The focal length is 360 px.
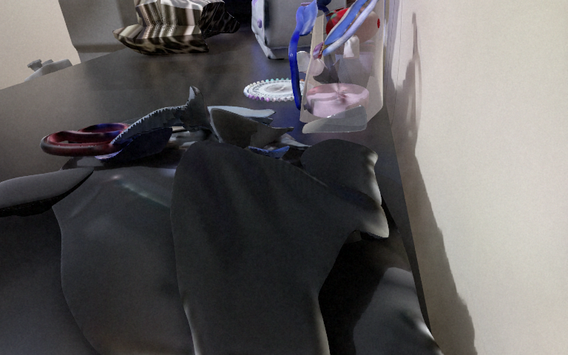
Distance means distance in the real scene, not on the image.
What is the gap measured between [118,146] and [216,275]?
14.1 cm

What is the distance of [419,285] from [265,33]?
1.392 feet

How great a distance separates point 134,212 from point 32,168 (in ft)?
0.419

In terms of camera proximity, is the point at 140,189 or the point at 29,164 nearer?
the point at 140,189

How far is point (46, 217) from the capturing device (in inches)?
7.67

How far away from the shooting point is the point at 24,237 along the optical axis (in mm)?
180

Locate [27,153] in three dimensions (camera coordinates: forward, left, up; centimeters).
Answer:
(27.1, 19.2, 1.8)

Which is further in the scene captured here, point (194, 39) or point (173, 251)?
point (194, 39)

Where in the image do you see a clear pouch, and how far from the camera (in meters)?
(346, 66), 0.276 meters

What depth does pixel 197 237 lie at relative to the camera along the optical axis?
0.434ft

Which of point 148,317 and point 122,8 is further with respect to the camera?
point 122,8

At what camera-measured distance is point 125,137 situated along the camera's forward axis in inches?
8.54

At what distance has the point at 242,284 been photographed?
0.116m

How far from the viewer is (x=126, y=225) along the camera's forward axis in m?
0.164

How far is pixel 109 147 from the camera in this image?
22.2cm

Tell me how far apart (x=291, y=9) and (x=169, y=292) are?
1.429 ft

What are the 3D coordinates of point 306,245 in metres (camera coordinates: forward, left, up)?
(0.125, -0.008, -0.023)

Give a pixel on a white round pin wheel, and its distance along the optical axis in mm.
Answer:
(276, 91), 374 mm

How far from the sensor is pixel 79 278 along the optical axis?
0.462ft
